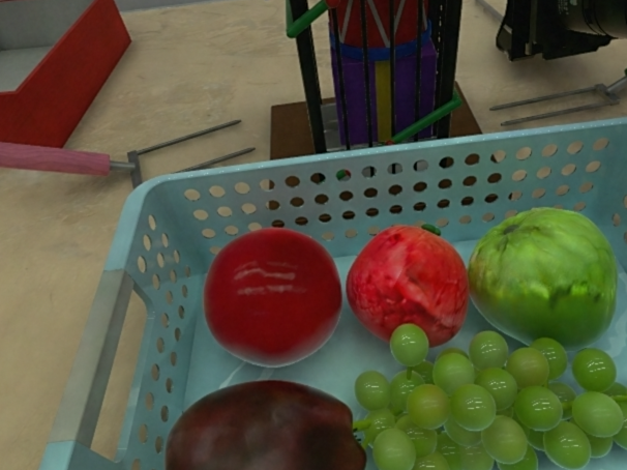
### In terms of distance to the camera, which is greater: the black barred tower at column 288, row 135 or the green fake grapes at column 498, row 411?
the black barred tower

### In terms of distance to the camera, which is greater: the red fake fruit at column 430, row 280 or the surface at column 314, row 139?
the surface at column 314, row 139

### In terms of distance to the camera, which is greater: the green round fake fruit at column 554, row 276 or the surface at column 52, row 302?
the surface at column 52, row 302

### In terms of distance to the camera, which is greater: the surface at column 288, row 32 or the surface at column 356, row 93?
the surface at column 356, row 93

